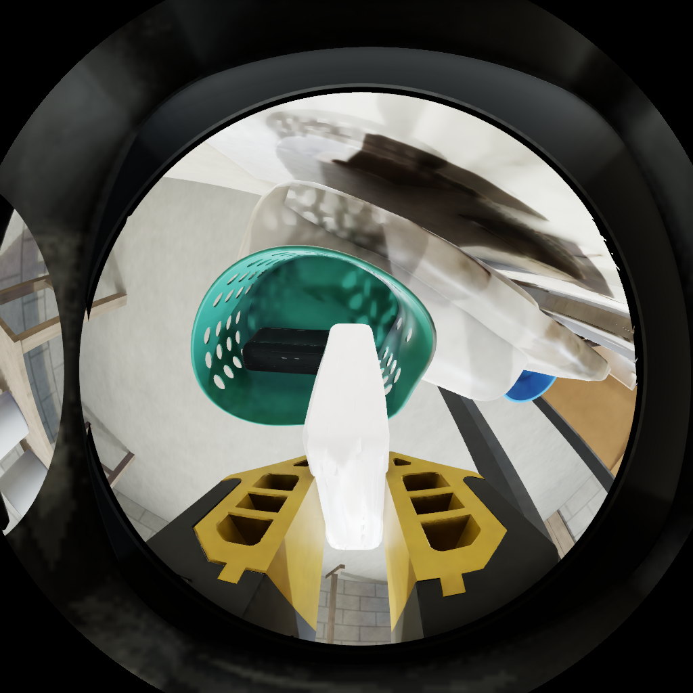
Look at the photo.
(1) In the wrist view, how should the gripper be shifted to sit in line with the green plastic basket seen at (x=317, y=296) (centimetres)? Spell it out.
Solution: Left: four centimetres / up: two centimetres
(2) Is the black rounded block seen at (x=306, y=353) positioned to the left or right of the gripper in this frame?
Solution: Left
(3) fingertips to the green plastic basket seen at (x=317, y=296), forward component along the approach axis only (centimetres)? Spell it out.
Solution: Twenty-two centimetres
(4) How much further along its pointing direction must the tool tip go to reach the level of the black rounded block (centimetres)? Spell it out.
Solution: Sixteen centimetres
